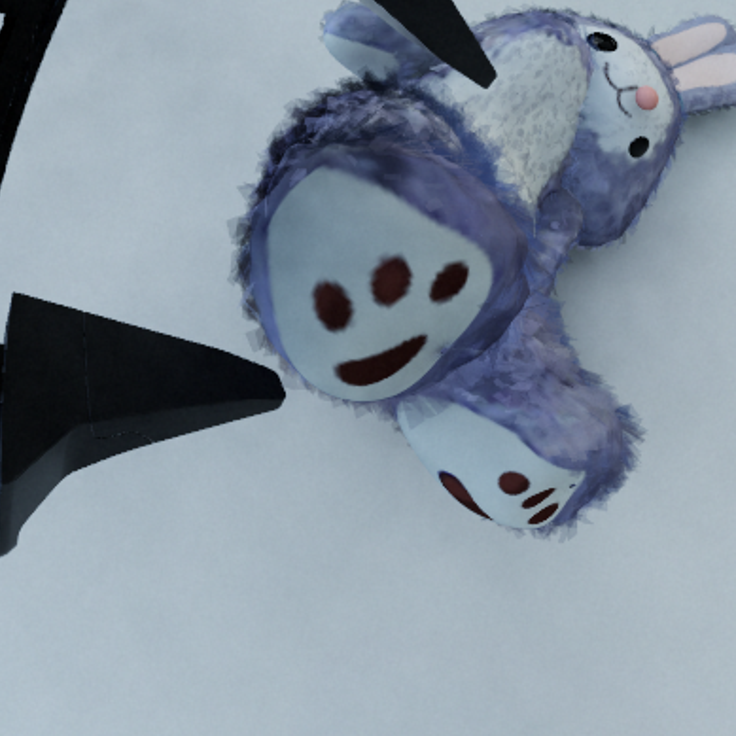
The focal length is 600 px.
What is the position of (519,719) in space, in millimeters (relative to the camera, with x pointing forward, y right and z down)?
(201, 54, 138)

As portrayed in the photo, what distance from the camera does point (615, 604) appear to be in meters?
0.217

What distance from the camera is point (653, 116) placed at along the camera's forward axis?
22.8 cm

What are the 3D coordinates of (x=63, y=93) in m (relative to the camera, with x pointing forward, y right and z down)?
(0.392, -0.242, -0.207)

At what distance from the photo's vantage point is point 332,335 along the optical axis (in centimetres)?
11.0

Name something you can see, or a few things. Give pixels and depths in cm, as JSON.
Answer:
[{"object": "purple rabbit doll", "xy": [419, 265], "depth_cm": 9.7}]

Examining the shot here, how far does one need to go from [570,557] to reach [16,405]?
0.207 meters

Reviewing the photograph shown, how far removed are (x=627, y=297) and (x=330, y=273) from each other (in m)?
0.225

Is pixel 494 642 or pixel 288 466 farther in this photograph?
pixel 288 466

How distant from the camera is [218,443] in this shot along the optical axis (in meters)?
0.263

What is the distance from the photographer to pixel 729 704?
19.1 centimetres

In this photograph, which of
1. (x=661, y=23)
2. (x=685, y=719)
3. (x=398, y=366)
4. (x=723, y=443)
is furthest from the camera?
(x=661, y=23)

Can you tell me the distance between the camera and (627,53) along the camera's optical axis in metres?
0.225

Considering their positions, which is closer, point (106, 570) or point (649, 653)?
point (649, 653)

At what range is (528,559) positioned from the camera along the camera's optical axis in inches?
9.03

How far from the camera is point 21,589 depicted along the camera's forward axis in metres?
0.241

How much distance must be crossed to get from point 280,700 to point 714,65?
0.431m

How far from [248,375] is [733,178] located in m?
0.324
